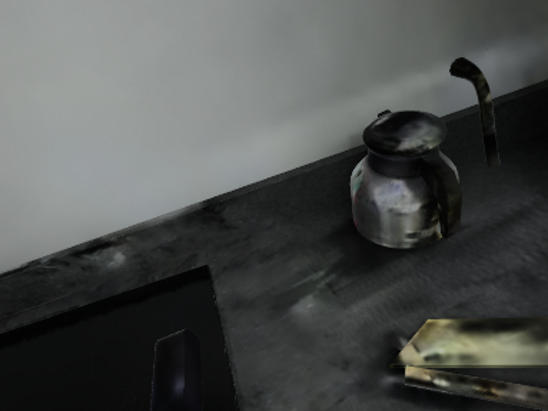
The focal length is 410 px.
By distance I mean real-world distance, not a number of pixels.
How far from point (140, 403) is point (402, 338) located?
0.392 meters

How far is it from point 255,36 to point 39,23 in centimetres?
29.4

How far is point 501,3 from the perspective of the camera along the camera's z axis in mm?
694

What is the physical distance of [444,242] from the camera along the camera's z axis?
70.6 centimetres

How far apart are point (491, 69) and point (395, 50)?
192 millimetres

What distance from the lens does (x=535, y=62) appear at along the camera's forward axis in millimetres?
783

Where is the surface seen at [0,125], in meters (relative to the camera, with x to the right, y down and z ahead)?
(-0.408, -0.120, 0.561)

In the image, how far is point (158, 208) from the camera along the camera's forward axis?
735mm

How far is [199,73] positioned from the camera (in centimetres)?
61.0

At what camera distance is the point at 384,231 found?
69.4 cm

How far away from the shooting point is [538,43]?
76.1cm

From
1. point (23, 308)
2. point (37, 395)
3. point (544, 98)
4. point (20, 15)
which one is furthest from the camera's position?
point (544, 98)

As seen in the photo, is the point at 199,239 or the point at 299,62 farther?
the point at 199,239

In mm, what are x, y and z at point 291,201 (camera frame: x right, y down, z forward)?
(27, -6, 783)

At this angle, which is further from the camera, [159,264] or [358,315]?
[159,264]

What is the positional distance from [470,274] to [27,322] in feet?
2.590

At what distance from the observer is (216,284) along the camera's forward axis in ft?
2.375
